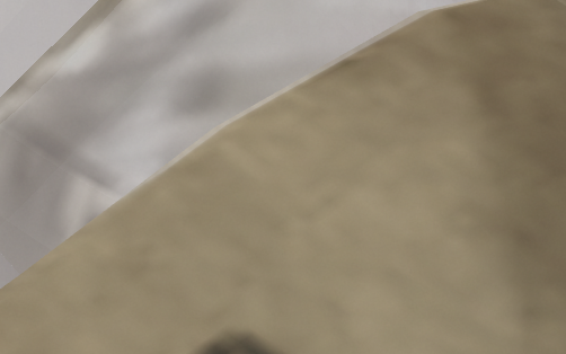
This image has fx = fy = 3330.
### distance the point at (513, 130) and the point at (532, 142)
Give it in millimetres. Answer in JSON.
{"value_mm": 3}

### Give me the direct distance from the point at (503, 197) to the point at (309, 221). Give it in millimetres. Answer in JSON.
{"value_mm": 27}

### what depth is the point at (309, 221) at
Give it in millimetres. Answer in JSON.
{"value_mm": 438}

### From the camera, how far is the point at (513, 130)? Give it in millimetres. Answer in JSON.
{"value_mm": 453}

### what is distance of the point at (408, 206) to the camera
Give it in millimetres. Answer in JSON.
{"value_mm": 442}

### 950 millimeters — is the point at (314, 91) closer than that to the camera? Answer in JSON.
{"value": true}

